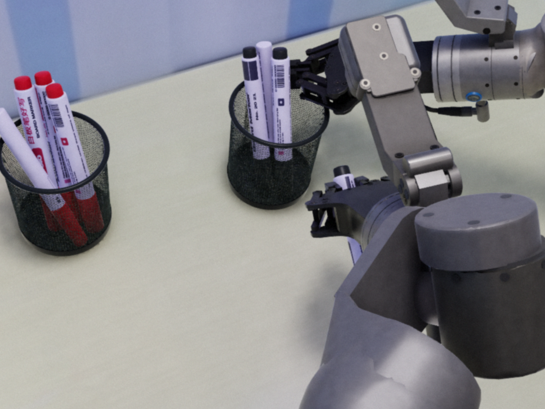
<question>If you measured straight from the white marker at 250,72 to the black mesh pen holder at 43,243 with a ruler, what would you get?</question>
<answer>About 24.4 centimetres.</answer>
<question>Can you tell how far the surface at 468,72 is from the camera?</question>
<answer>About 64.8 centimetres.</answer>
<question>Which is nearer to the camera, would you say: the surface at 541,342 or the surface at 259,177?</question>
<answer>The surface at 541,342.</answer>
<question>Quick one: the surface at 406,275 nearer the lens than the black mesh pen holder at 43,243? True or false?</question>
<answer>True.</answer>
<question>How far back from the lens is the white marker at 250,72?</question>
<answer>About 70.5 centimetres.</answer>
